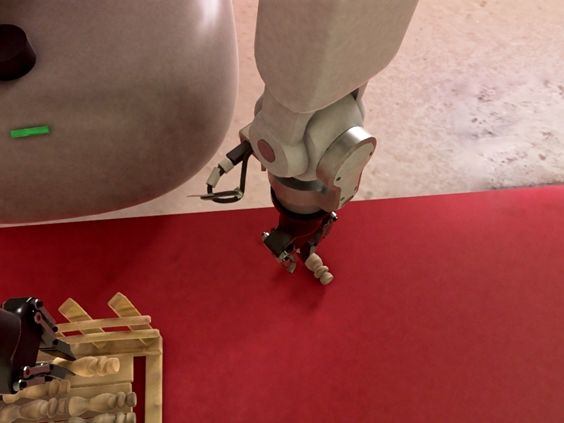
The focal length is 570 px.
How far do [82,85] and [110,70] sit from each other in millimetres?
37

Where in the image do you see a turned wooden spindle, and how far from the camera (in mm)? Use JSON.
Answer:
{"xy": [316, 266], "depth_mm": 812}

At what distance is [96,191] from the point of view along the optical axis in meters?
0.749

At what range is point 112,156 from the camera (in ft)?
2.306

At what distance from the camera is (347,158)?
0.460 metres

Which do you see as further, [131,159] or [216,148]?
[216,148]

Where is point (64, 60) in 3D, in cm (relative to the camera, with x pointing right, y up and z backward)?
(-26.1, 18.1, -68.1)

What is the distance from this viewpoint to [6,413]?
2.184 feet

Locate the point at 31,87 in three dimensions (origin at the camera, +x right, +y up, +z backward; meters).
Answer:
(-0.292, 0.145, -0.664)

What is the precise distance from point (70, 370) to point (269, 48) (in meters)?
0.440

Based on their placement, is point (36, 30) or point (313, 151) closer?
point (313, 151)

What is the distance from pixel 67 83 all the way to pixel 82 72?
0.023m

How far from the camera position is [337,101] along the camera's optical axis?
1.519 ft

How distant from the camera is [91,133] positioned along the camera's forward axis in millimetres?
675

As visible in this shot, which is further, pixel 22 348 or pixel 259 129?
pixel 22 348

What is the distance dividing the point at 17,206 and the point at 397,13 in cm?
58.2

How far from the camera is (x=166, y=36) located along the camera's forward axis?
70.7 centimetres

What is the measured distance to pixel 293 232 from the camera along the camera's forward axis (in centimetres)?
63.1
